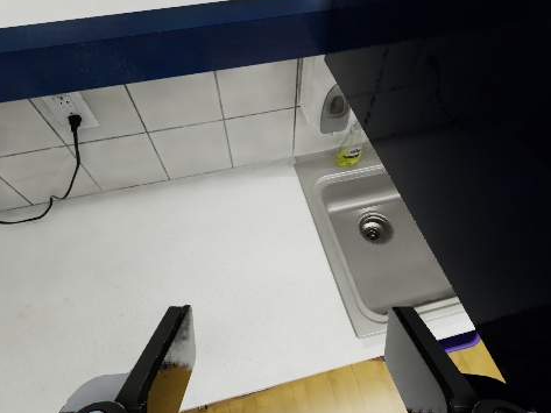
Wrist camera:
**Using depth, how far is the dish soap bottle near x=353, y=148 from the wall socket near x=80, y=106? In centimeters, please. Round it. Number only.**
71

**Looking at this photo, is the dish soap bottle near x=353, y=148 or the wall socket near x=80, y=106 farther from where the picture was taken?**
dish soap bottle

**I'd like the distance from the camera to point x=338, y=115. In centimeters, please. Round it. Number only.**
79

